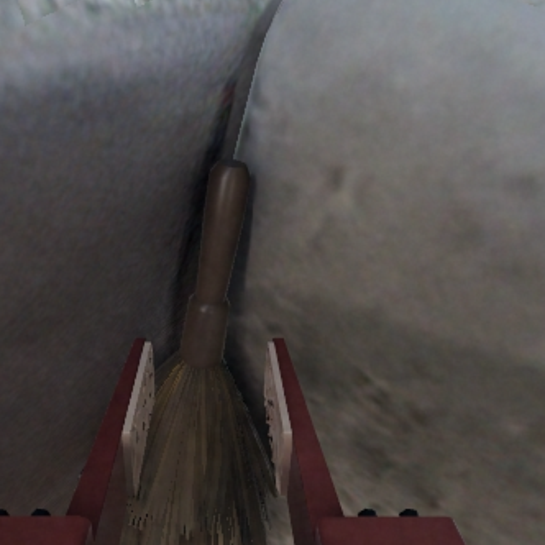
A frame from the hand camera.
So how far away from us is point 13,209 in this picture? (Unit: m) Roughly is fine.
0.09
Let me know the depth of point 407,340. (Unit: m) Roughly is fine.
0.15
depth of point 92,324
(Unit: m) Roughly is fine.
0.16
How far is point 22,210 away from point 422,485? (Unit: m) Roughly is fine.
0.17
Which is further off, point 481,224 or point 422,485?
point 422,485
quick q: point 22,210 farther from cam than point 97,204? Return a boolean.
false
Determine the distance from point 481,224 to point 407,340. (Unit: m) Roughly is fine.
0.05
